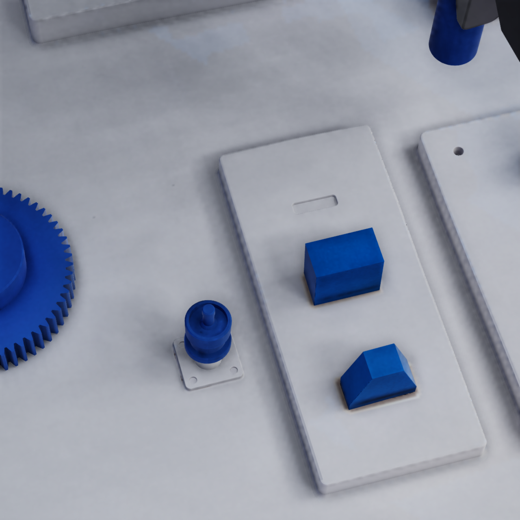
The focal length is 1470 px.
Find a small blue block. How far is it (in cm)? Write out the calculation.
Location: (388, 379)
Edges: (340, 385), (409, 366)
Apparent span = sqrt((409 - 340)**2 + (385 - 366)**2) = 72 px
Actual span ~ 2.1 cm
Distance from the camera = focal length * actual span / apparent span = 1470 * 2.1 / 72 = 42.9 cm
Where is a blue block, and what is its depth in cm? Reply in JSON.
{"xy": [353, 269], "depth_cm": 43.0}
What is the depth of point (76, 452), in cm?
42.7
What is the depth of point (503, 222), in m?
0.46
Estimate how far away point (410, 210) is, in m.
0.47
